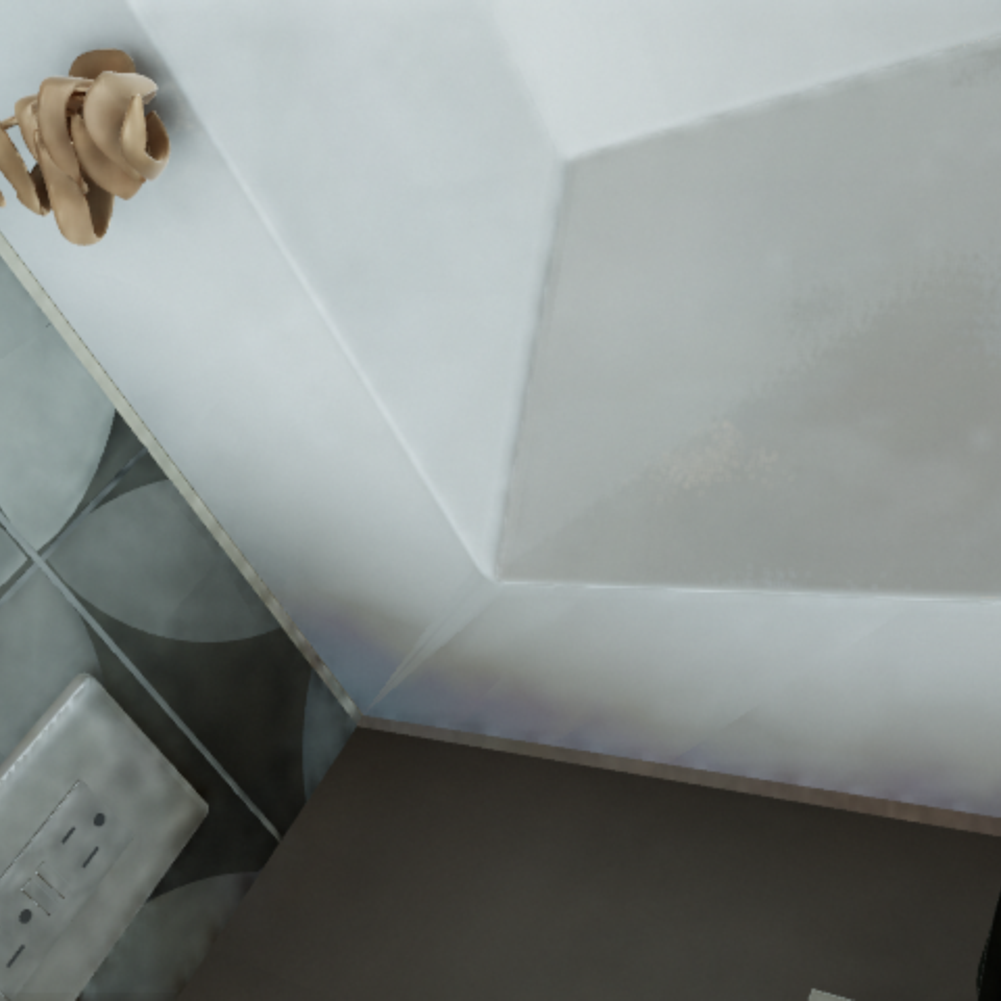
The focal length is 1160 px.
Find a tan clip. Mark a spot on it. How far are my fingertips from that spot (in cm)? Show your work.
Where the fingertips would meet: pixel (468, 799), depth ≈ 10.5 cm
Tan clip: pixel (80, 126), depth ≈ 28.1 cm
Forward = object depth - fingertip depth = 28.1 - 10.5 = 17.6 cm
Right of the fingertips ≈ -7.8 cm
Down from the fingertips ≈ -11.8 cm
Straight-line distance = sqrt(forward^2 + right^2 + down^2) = sqrt(17.6^2 + (-7.8)^2 + (-11.8)^2) = 22.6 cm
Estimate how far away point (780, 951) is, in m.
0.332
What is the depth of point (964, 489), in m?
0.282
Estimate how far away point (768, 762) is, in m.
0.367
